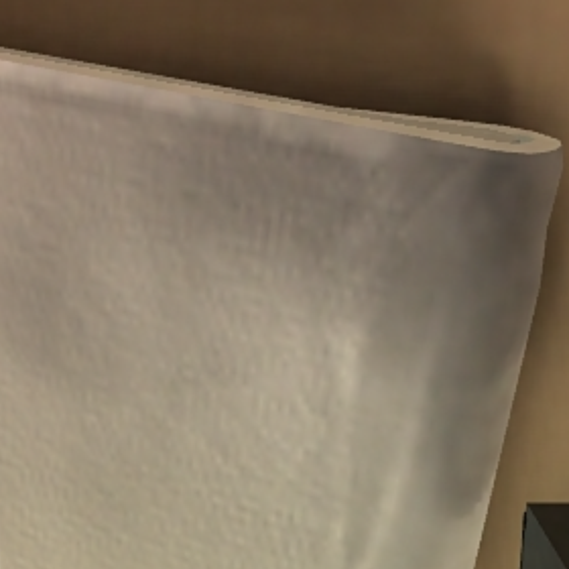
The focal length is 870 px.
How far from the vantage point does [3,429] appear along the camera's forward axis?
14.8 centimetres

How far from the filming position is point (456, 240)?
0.364 feet

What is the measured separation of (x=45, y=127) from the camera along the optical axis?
12.0 centimetres

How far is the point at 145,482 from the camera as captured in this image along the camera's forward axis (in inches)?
5.62

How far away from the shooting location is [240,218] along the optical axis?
0.386 feet

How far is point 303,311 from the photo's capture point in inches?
4.77

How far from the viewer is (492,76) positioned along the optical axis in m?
0.13

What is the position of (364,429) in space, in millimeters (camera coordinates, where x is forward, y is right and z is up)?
(127, 11, -20)

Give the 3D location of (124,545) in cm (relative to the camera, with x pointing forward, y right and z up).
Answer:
(15.0, -2.6, -4.2)

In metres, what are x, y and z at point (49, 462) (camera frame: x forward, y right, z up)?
(0.147, -0.039, -0.029)

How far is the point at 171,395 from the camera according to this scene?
5.28 inches

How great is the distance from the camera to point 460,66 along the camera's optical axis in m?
0.13
